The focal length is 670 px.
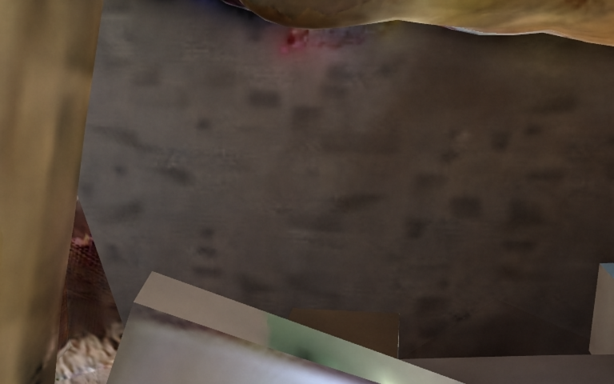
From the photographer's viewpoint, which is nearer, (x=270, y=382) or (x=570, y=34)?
(x=270, y=382)

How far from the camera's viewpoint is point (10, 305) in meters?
0.141

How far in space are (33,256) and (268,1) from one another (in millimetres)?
103

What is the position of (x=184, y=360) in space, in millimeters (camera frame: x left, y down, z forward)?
(26, 36, 142)

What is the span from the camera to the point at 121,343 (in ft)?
0.467

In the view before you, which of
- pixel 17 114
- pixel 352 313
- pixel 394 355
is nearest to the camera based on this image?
pixel 17 114

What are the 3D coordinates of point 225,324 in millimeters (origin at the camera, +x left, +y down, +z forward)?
(18, 28, 143)

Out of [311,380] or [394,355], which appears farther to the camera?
[394,355]

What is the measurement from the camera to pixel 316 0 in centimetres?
19.7

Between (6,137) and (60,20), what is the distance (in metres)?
0.025

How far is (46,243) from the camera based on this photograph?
14.7 cm

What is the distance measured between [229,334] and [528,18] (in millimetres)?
125

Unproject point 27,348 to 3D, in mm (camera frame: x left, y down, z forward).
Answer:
(63, 35, 151)

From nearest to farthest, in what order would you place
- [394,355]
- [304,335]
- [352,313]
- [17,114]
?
[17,114], [304,335], [394,355], [352,313]

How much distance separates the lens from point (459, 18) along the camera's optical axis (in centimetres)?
19.7

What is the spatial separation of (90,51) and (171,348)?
6.6 cm

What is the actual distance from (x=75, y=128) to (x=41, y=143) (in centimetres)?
1.3

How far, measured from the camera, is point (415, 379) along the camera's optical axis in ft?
0.477

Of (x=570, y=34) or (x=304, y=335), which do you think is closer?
(x=304, y=335)

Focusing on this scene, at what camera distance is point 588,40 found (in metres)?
0.200

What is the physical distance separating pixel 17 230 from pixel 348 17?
0.112 meters

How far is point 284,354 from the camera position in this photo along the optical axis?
0.139 meters

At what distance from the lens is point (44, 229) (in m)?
0.145
